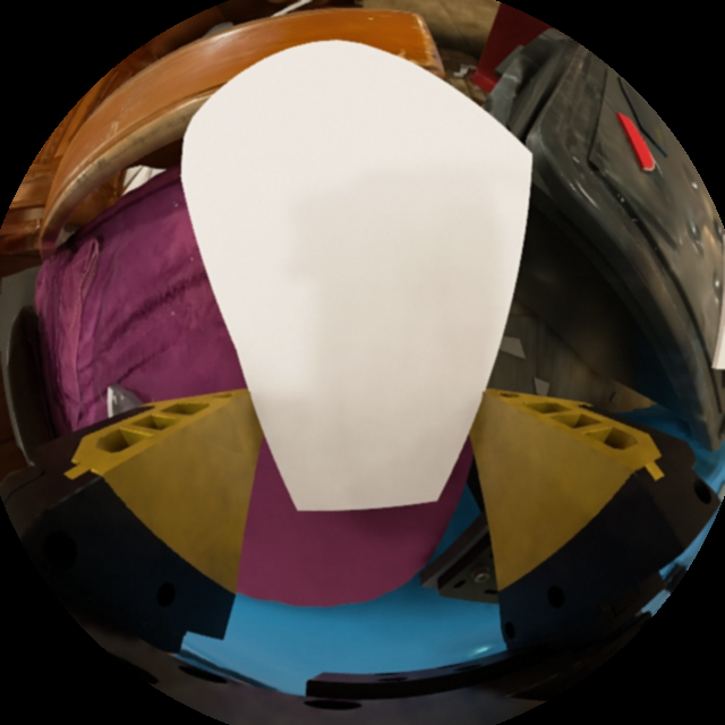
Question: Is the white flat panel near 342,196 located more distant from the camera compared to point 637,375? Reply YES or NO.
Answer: NO

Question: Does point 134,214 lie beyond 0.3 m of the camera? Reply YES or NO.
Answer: NO

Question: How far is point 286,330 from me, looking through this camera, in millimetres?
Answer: ~73 mm

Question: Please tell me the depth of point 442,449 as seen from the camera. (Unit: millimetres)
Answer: ~80 mm

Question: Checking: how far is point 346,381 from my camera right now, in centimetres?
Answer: ~7.5 cm

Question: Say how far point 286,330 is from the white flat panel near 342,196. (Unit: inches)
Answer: ~1.6 in

